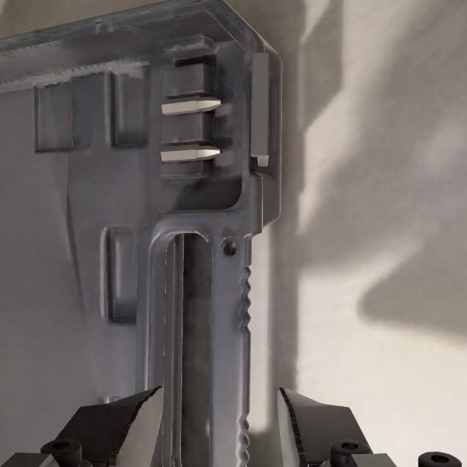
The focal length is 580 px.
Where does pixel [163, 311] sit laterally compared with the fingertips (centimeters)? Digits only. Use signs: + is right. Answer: -2.2
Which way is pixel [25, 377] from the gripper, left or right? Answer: left
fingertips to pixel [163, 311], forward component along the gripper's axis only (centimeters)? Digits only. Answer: 5.2
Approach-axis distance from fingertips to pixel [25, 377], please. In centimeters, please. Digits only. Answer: 10.9
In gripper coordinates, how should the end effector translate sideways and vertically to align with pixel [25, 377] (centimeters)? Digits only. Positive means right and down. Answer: [-9.3, 2.8]
